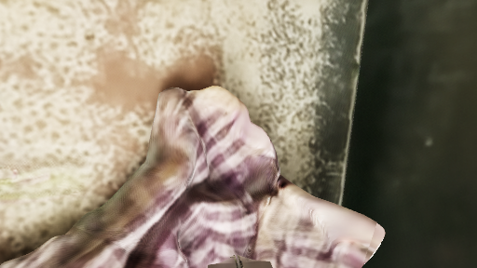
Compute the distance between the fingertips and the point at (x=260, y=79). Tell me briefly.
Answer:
Close to 115mm.
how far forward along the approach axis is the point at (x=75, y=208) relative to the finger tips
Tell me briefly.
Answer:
Approx. 25mm.
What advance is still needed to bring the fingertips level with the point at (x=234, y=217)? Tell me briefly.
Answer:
Approximately 43mm.
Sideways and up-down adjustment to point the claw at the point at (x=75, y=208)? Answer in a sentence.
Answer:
It needs 79mm to the left and 19mm up.
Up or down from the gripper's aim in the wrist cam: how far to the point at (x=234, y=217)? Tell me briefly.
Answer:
9mm up.
